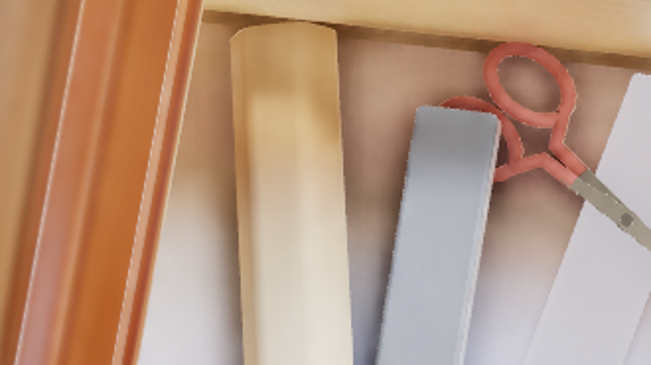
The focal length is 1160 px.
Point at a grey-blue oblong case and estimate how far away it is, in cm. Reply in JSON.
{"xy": [448, 184], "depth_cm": 36.3}
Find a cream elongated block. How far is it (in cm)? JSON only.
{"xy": [285, 162], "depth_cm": 36.1}
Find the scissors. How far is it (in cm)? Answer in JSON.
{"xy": [596, 190], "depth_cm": 36.3}
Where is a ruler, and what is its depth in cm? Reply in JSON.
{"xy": [586, 346], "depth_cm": 36.4}
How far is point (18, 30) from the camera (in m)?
0.145
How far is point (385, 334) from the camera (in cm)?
36.7
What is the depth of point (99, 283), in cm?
17.7
